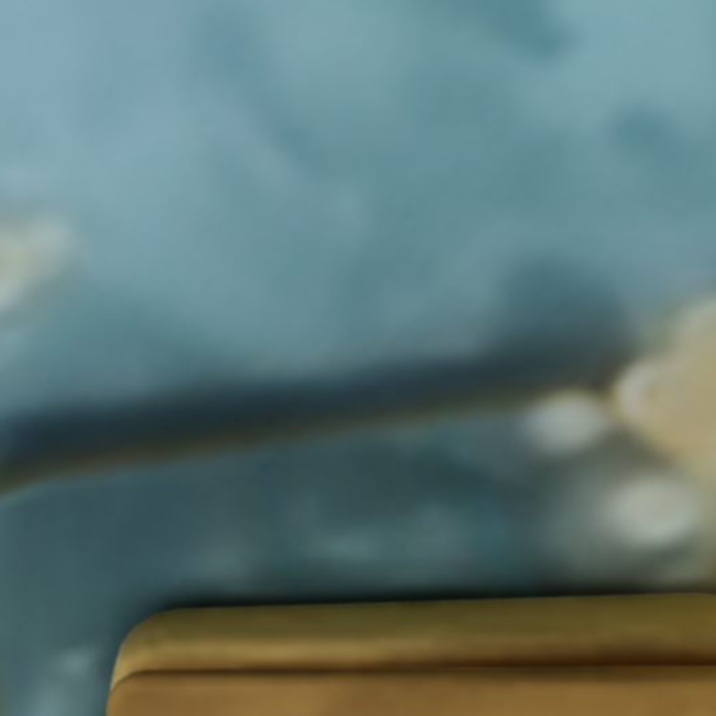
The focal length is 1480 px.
[request] Tell me how far into the scene pixel (6,228) sits, measured from the camera. Answer in millimetres.
[reply] 138
[request] distance from pixel (525,546) to pixel (645,281)? Answer in millimetres.
[reply] 30
[request] Distance of pixel (300,483) relative to pixel (678,93)? Answer in millimetres.
[reply] 53
[request] What's the depth of pixel (300,483) in this frame? Answer in millimetres.
[reply] 148
[request] dist pixel (150,78) to pixel (103,60)? Answer in millimetres.
[reply] 4
